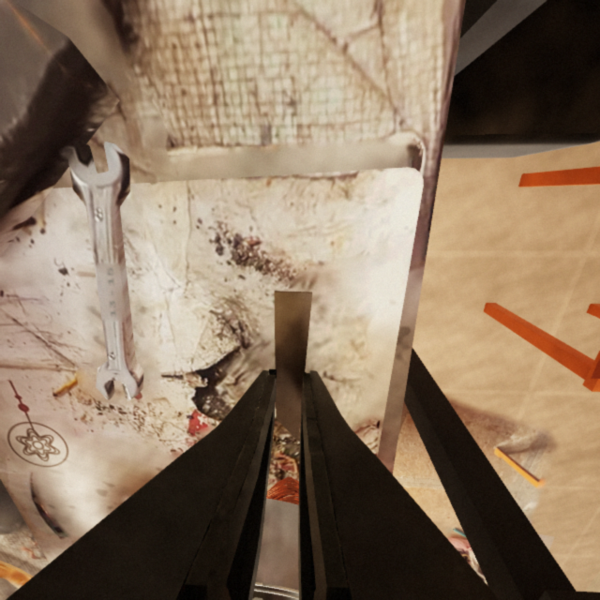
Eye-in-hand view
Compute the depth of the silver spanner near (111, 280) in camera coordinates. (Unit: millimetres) 108
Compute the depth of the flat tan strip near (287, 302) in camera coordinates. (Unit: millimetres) 83
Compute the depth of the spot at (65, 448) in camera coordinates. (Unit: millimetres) 151
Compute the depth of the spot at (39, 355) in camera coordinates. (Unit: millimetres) 128
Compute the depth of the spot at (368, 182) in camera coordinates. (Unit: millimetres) 94
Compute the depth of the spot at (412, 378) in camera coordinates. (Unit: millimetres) 555
